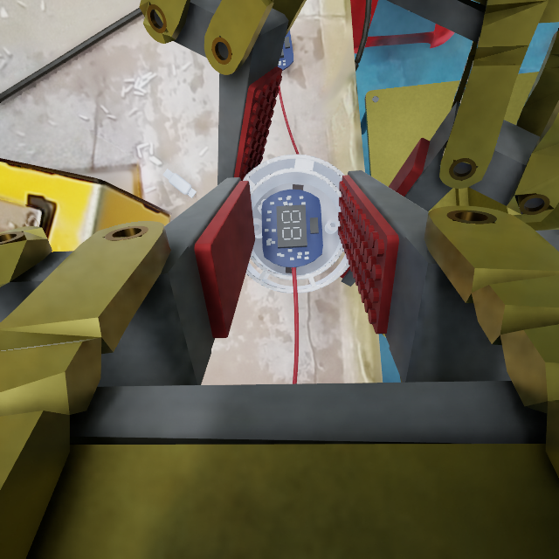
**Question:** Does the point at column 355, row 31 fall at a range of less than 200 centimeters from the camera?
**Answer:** Yes

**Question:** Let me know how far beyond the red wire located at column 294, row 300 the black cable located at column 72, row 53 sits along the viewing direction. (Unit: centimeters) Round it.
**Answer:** 8 centimeters farther.

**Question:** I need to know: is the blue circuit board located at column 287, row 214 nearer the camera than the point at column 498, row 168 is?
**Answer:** No

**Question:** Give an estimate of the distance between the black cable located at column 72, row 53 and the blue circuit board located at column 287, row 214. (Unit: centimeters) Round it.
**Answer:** I'd say 20 centimeters.

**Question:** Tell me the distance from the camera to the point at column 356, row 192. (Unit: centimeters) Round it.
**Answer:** Somewhere near 8 centimeters.

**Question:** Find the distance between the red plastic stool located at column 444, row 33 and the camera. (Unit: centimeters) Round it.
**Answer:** 84 centimeters, roughly.

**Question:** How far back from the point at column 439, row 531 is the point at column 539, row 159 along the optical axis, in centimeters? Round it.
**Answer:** Depth difference is 6 centimeters.

